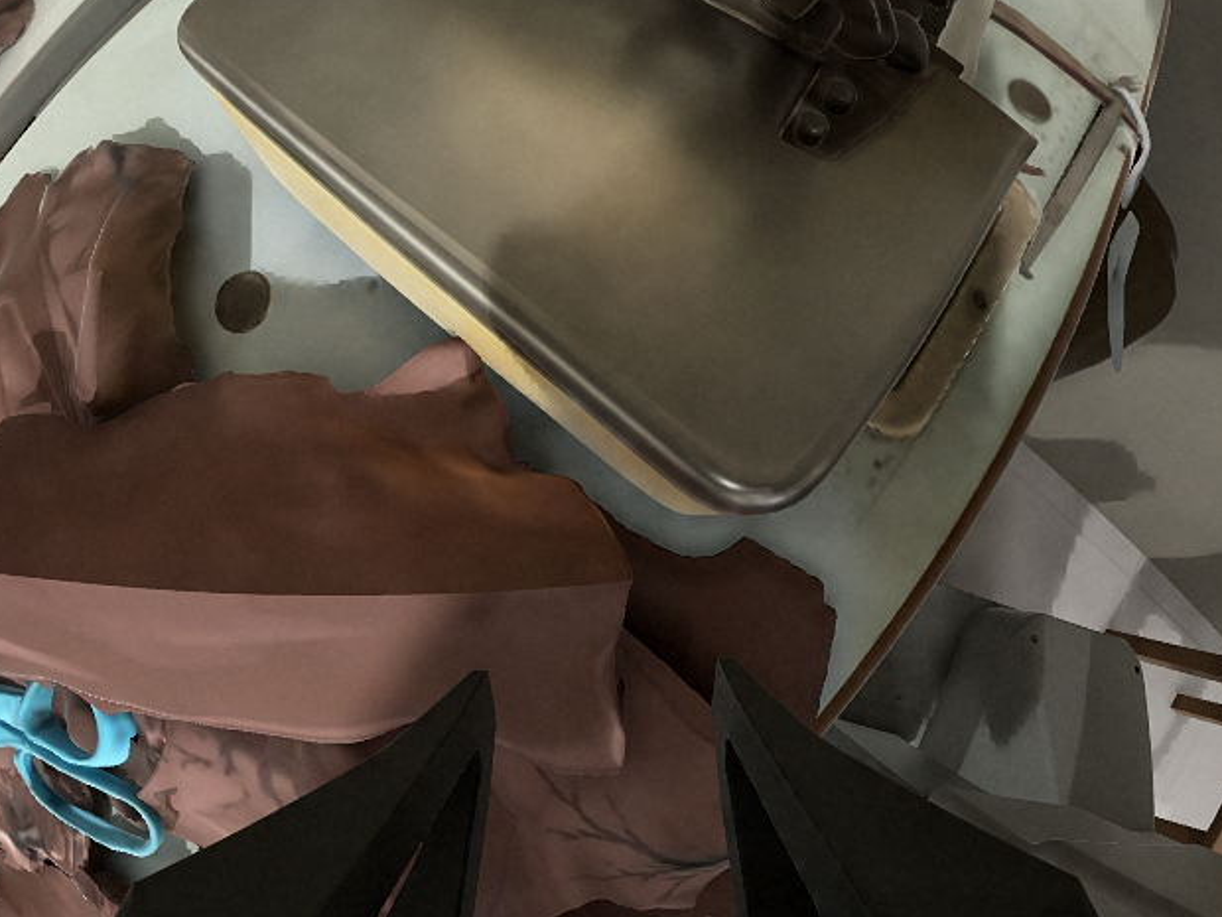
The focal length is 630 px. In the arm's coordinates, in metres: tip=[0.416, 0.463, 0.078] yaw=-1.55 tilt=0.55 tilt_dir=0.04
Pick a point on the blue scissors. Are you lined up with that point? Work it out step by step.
Blue scissors: at (6, 706)
Going straight down, the gripper lands at: (606, 660)
Offset right in the image ≈ -0.226 m
Offset up in the image ≈ -0.054 m
Image right, in the arm's axes = (cos(yaw), sin(yaw)) = (cos(-1.55), sin(-1.55)) = (0.021, -1.000)
Image up, in the arm's axes = (-sin(yaw), cos(yaw)) = (1.000, 0.021)
Move = offset right * image right + offset up * image up = -0.226 * (0.021, -1.000) + (-0.054) * (1.000, 0.021) = (-0.059, 0.225) m
Target = tip + move = (0.416, 0.463) + (-0.059, 0.225) = (0.357, 0.688) m
Length of the move = sqrt((-0.059)^2 + 0.225^2) = 0.233 m
Lined up (within 0.02 m)? 0.233 >= 0.02, so no
